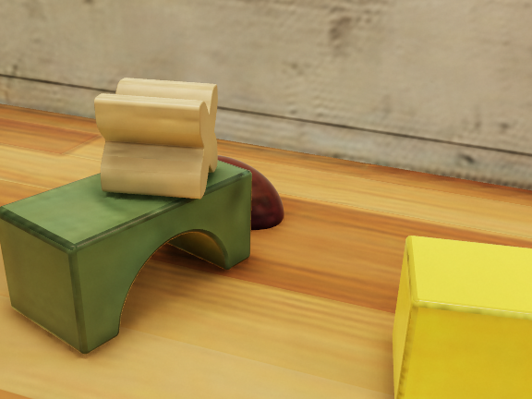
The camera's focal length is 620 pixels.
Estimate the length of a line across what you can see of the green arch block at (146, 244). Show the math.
Actual span ~ 6.6 cm
Endpoints: (8, 291), (251, 209)
Span in the image = sqrt((251 - 8)**2 + (291 - 209)**2) = 256 px
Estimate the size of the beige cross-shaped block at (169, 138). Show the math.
Actual span ~ 3.0 cm
Endpoints: (101, 134), (216, 142)
Span in the image = sqrt((216 - 101)**2 + (142 - 134)**2) = 115 px
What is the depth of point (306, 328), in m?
0.157
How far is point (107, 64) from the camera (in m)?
0.286
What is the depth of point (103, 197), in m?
0.153
